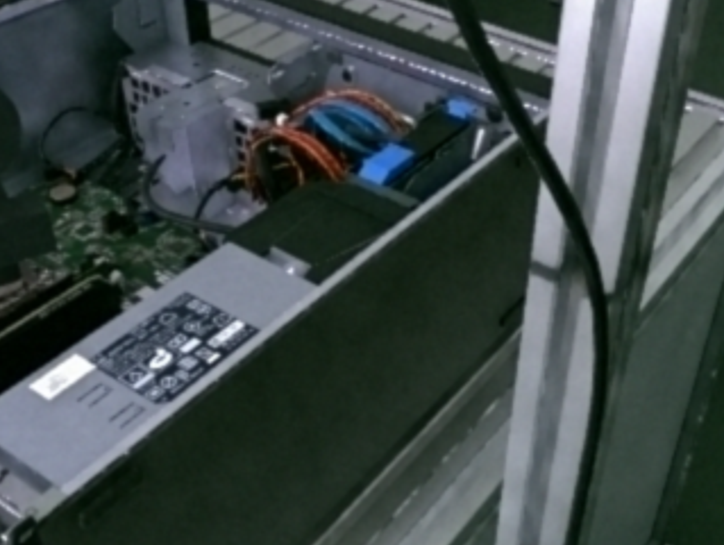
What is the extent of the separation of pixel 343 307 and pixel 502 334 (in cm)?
24.5

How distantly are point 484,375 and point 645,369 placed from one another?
285 millimetres

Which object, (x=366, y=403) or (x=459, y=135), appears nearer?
(x=366, y=403)

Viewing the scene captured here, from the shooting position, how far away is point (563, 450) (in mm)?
345

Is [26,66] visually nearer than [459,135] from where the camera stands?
No

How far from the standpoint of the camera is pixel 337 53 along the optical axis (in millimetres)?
763

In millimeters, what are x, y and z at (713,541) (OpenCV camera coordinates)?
(579, 443, 1570)

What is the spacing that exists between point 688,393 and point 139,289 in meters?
0.735

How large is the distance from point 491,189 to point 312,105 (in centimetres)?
17.4

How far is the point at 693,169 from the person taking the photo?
3.001ft

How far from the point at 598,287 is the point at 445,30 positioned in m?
0.924

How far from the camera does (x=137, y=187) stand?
0.869 meters

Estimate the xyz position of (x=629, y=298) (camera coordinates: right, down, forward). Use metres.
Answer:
(0.088, 0.008, 0.316)

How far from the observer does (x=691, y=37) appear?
25.9 centimetres

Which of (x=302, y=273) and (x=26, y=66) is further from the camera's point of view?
(x=26, y=66)

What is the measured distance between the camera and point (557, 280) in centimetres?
30.6

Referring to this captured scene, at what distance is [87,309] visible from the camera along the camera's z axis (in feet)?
2.115

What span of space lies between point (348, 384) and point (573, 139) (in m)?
0.310

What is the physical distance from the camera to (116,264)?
743mm

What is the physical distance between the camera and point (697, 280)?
97.2cm

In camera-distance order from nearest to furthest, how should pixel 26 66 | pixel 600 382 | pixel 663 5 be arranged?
pixel 663 5
pixel 600 382
pixel 26 66

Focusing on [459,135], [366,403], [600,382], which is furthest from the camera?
[459,135]

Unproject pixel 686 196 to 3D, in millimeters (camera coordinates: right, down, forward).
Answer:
(297, -70, 879)
